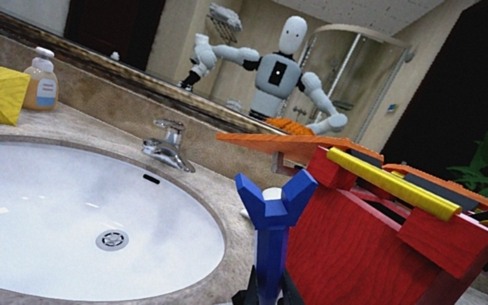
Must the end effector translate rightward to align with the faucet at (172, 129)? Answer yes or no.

No

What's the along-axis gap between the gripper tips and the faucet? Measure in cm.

Around 39.6 centimetres

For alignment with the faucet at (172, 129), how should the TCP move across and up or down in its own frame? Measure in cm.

Left 18.7 centimetres and down 4.1 centimetres

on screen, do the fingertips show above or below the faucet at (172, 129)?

Below

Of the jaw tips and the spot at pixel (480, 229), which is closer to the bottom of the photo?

The jaw tips

